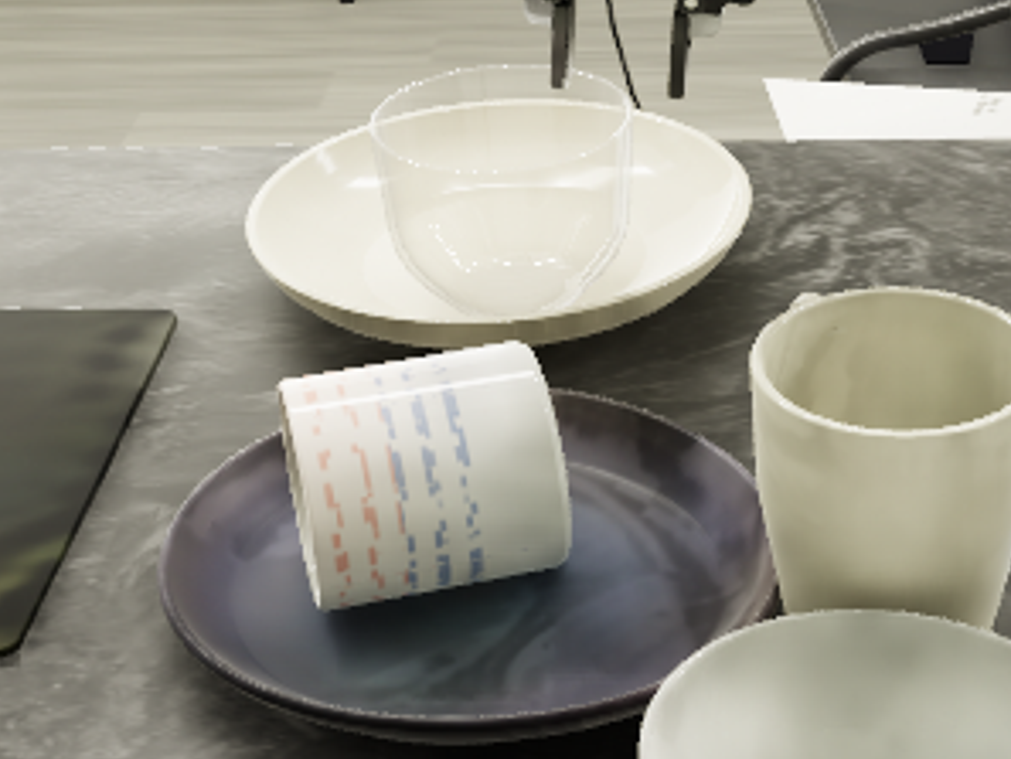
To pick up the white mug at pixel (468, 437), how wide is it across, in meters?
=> 0.079 m
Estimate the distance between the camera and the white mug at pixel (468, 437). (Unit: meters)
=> 0.738 m
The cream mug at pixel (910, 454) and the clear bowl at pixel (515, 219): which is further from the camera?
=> the clear bowl
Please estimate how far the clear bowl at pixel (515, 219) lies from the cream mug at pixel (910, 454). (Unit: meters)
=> 0.274 m
